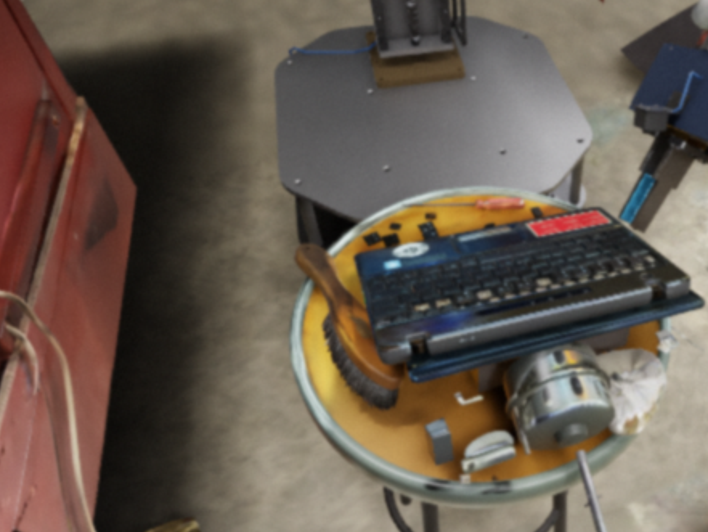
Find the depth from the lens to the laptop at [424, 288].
Around 64.8 cm
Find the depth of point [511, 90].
Around 124.8 cm
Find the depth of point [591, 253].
Around 64.8 cm
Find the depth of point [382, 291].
Around 65.8 cm
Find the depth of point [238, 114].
Around 203.4 cm
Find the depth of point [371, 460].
Around 62.1 cm
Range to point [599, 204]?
Around 158.3 cm
